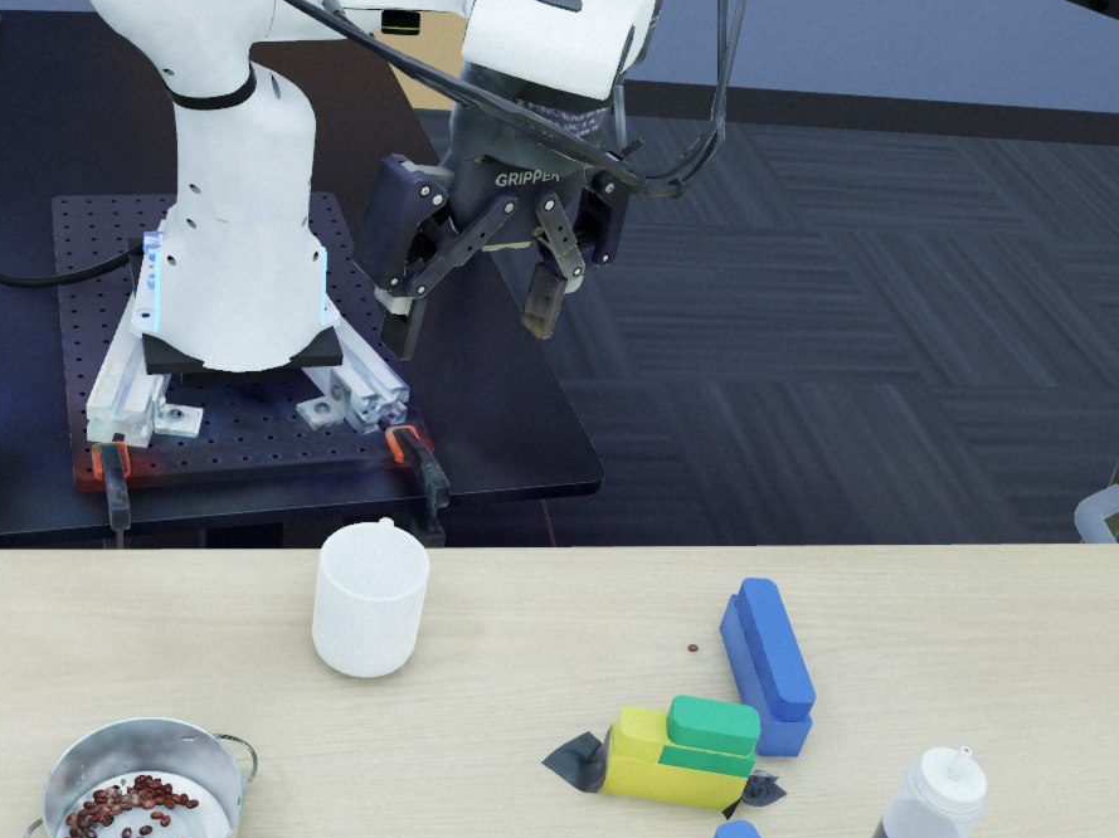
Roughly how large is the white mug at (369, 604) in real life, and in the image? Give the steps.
Actual size ≈ 11.0 cm
Edges: (362, 676), (378, 523)
Apparent size = sqrt((378 - 362)^2 + (676 - 523)^2) = 154 px
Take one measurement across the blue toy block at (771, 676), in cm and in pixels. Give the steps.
Actual size ≈ 13.6 cm
Edges: (742, 581), (796, 757)
Apparent size = sqrt((796 - 742)^2 + (757 - 581)^2) = 184 px
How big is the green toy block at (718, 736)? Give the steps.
Actual size ≈ 6.0 cm
Edges: (665, 728), (756, 743)
Apparent size = sqrt((756 - 665)^2 + (743 - 728)^2) = 92 px
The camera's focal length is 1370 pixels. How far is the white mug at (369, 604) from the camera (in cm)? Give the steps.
Distance from the camera = focal length * actual size / apparent size = 1370 * 11.0 / 154 = 97.9 cm
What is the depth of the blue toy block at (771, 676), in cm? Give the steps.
Distance from the camera = focal length * actual size / apparent size = 1370 * 13.6 / 184 = 101.3 cm
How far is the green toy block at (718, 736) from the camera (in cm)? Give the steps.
Distance from the camera = focal length * actual size / apparent size = 1370 * 6.0 / 92 = 89.3 cm
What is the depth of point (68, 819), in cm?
86.0
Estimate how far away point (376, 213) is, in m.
0.641
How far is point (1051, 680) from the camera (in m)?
1.110
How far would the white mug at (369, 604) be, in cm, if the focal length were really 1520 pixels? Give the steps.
Distance from the camera = focal length * actual size / apparent size = 1520 * 11.0 / 154 = 108.6 cm
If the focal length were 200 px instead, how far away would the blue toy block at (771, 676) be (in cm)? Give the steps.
Distance from the camera = focal length * actual size / apparent size = 200 * 13.6 / 184 = 14.8 cm
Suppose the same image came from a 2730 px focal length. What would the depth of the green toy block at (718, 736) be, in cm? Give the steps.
Distance from the camera = focal length * actual size / apparent size = 2730 * 6.0 / 92 = 178.0 cm
